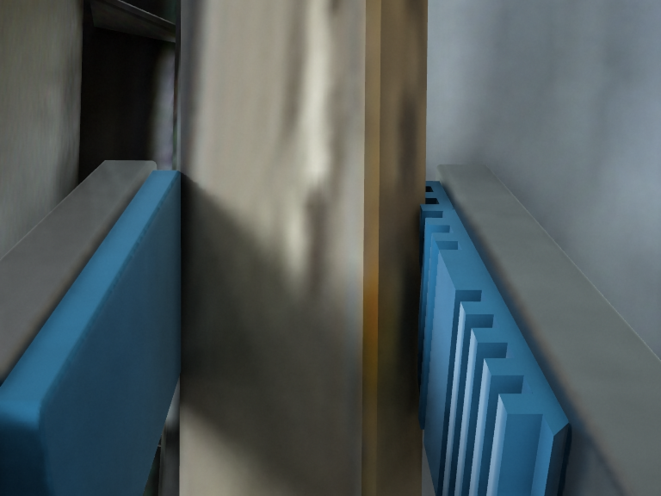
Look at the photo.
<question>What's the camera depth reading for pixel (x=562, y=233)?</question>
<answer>10.4 cm</answer>
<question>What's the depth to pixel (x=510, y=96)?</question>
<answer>10.9 cm</answer>
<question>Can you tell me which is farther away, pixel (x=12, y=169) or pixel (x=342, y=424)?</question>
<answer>pixel (x=12, y=169)</answer>
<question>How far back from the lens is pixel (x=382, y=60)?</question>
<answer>6.8 cm</answer>
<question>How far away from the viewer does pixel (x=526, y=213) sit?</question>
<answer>6.8 cm</answer>
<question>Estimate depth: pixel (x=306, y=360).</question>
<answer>7.2 cm</answer>
